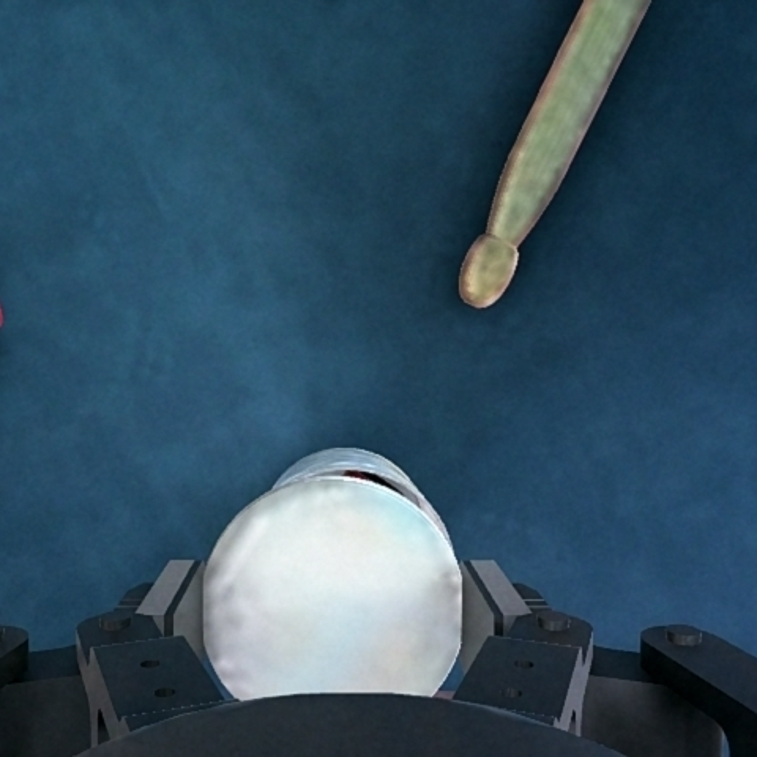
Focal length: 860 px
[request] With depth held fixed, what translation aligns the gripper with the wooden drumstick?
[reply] Right: 5.2 cm and up: 9.9 cm.
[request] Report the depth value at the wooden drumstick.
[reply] 23.4 cm.
